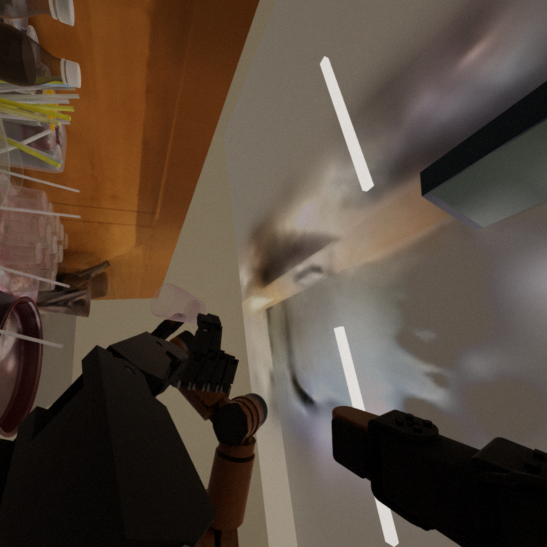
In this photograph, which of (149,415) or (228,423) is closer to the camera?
(149,415)

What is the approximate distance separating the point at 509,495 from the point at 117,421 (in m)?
0.120

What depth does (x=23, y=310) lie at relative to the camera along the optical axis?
2.308ft

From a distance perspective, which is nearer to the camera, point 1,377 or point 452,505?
point 452,505

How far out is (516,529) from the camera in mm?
82

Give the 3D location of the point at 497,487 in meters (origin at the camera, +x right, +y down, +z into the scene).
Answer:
(0.076, 0.073, 0.089)

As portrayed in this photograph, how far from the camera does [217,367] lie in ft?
1.680

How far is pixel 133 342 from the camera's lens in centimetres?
9.8

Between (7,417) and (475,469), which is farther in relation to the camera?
(7,417)

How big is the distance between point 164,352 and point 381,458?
0.375ft

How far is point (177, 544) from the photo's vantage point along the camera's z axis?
37mm

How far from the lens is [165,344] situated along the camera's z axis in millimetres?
137

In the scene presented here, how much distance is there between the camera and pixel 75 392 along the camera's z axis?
75 millimetres

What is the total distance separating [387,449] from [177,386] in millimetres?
426

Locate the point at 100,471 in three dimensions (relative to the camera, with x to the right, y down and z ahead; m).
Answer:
(-0.027, 0.031, 0.041)

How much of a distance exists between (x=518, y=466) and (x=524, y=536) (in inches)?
0.74

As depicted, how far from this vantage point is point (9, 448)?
0.067m
